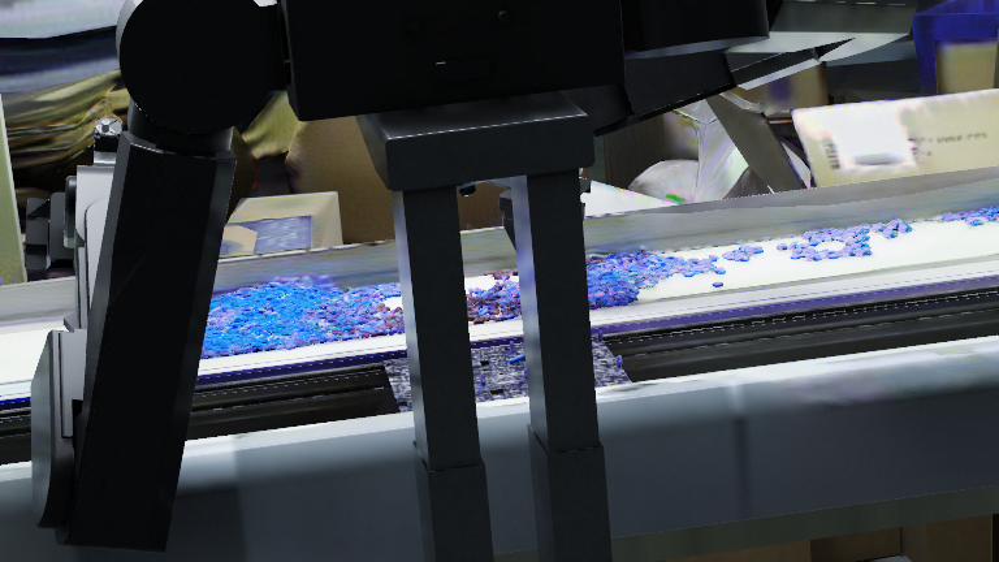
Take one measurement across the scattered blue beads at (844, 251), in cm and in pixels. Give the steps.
Actual size ≈ 7.2 cm
Edges: (801, 255), (870, 249)
Size in the image = √((870 − 801)² + (255 − 249)²) = 69 px
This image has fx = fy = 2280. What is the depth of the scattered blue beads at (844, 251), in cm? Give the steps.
Depth = focal length × actual size / size in the image = 2280 × 7.2 / 69 = 237.9 cm
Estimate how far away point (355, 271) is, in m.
2.441
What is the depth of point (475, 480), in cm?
175.9
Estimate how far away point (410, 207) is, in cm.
169.6
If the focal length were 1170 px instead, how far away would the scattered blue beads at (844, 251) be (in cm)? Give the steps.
Depth = focal length × actual size / size in the image = 1170 × 7.2 / 69 = 122.1 cm
